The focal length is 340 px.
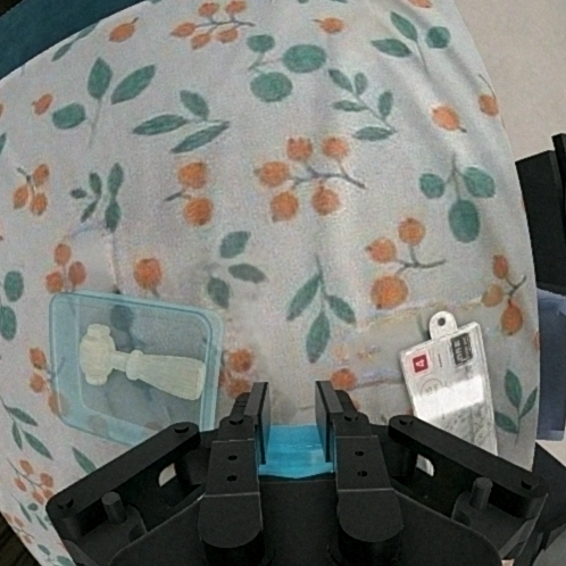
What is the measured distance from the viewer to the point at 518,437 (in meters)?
0.259

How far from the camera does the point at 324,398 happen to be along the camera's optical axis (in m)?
0.126

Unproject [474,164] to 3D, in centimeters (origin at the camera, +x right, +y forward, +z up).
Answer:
(15.6, 24.1, 10.7)

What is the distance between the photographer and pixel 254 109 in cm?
24.4

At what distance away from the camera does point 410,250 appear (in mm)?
249

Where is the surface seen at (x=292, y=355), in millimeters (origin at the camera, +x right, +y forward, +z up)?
(7, 257, -56)

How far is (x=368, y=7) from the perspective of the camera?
233 mm

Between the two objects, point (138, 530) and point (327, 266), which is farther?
point (327, 266)

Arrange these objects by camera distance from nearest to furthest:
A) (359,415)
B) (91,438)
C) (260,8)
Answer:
(359,415), (260,8), (91,438)

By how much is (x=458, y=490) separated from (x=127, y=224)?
0.899 ft

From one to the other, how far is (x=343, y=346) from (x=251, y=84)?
8.87 inches

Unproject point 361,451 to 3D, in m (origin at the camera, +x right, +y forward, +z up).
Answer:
(0.020, 0.076, -0.043)

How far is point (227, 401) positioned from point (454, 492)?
215mm

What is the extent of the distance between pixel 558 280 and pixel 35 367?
0.536 m

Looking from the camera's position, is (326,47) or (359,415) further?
(326,47)

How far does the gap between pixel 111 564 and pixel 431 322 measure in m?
0.258

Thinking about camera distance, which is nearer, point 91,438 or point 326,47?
point 326,47

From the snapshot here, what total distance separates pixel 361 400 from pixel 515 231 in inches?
8.01

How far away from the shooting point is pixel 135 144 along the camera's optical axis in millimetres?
248

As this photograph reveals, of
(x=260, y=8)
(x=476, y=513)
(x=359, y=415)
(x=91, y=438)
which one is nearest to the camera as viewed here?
(x=476, y=513)

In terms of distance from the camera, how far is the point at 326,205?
0.249 m

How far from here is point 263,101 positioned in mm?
244

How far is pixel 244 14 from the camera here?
0.237 m
